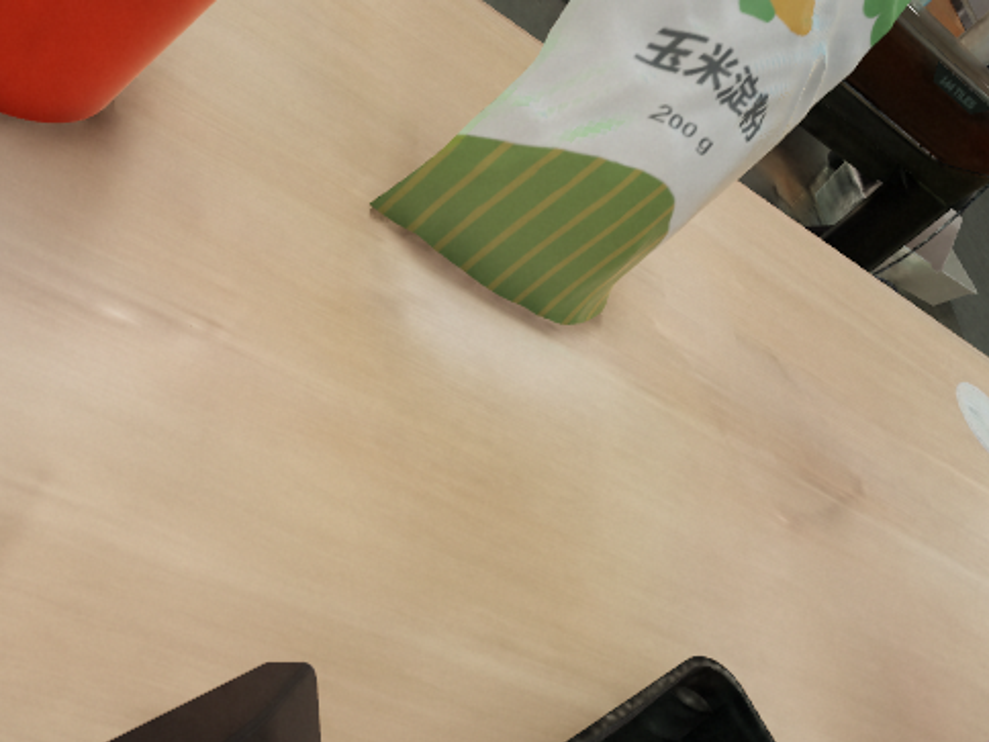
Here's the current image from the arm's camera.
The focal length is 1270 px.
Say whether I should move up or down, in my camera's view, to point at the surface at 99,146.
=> Up
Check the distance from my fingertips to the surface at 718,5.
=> Approx. 16.9 inches
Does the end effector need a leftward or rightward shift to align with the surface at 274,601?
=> Left
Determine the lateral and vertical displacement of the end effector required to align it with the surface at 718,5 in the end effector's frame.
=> Right: 1.2 inches / up: 3.0 inches
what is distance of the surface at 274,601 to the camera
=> Approx. 15.9 inches
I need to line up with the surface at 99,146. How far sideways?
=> Left: 7.7 inches
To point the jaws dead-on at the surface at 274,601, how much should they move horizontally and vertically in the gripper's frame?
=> Left: 4.6 inches / down: 4.4 inches
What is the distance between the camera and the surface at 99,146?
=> Approx. 18.2 inches
